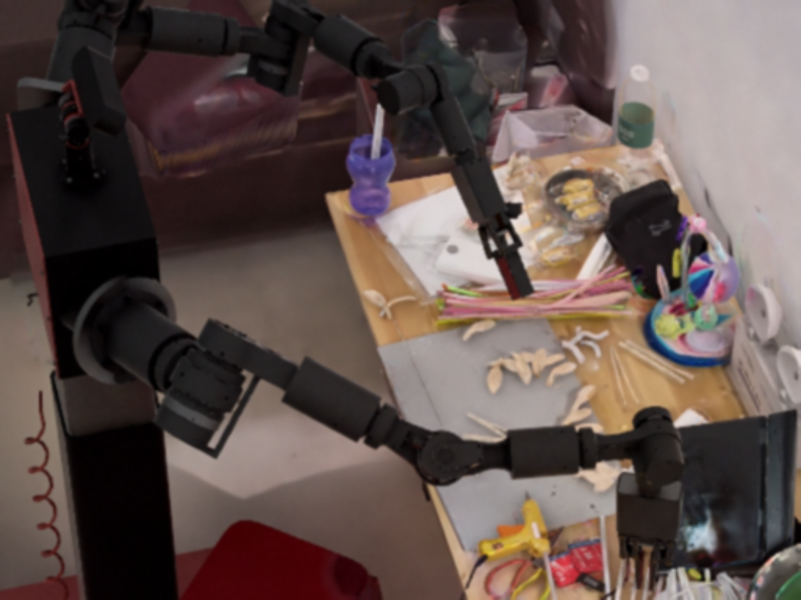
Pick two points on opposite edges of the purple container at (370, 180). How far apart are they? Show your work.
Real span ≈ 14.4 cm
Opposite edges: (370, 134), (370, 215)
Apparent span = 215 - 134 = 81 px
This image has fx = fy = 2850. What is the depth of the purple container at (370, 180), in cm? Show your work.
Distance = focal length · real span / apparent span = 2850 · 14.4 / 81 = 506.7 cm
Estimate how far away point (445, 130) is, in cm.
447.2
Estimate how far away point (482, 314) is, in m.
4.72
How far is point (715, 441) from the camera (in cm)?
446.1
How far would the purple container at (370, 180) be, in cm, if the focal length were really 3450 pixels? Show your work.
Distance = focal length · real span / apparent span = 3450 · 14.4 / 81 = 613.3 cm
